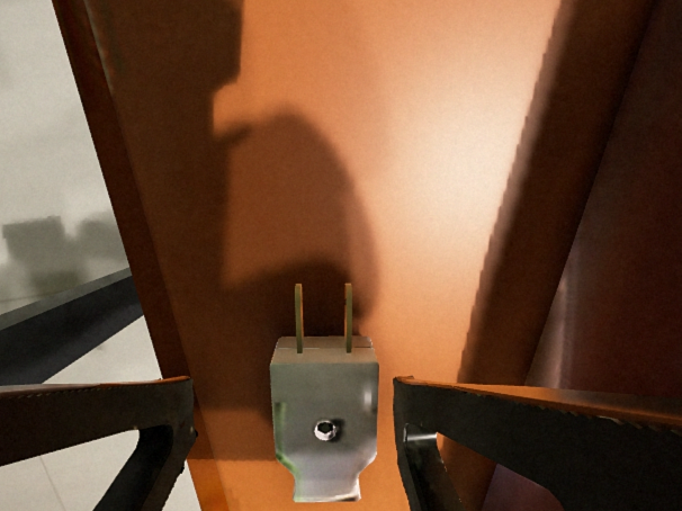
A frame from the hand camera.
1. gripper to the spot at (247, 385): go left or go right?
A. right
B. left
B.
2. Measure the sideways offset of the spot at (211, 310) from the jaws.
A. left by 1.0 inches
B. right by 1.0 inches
A.
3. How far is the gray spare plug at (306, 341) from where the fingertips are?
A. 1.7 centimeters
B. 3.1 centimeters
A.
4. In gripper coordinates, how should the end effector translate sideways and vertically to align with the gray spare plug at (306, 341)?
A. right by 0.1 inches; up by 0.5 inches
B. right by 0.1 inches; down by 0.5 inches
A.
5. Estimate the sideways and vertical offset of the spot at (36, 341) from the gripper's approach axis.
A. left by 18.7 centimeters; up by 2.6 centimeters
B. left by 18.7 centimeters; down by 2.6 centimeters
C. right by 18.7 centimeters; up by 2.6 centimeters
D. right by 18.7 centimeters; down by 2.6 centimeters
B.
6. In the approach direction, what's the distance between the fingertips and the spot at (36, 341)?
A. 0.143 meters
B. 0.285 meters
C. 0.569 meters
A.
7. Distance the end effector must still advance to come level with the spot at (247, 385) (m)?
0.017 meters
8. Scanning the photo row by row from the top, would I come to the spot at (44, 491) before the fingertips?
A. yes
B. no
B.
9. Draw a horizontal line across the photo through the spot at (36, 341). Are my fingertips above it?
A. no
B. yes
A.
